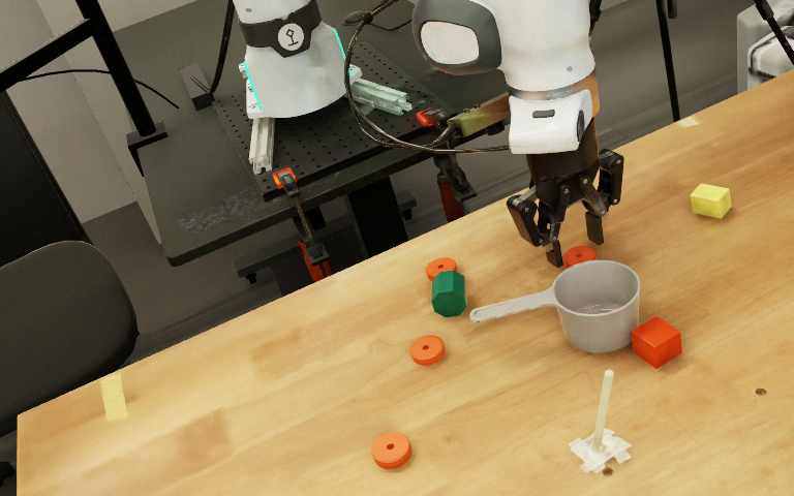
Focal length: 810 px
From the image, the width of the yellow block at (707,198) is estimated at 1.4 inches.
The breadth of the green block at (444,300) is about 1.5 inches.
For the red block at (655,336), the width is 1.8 inches.
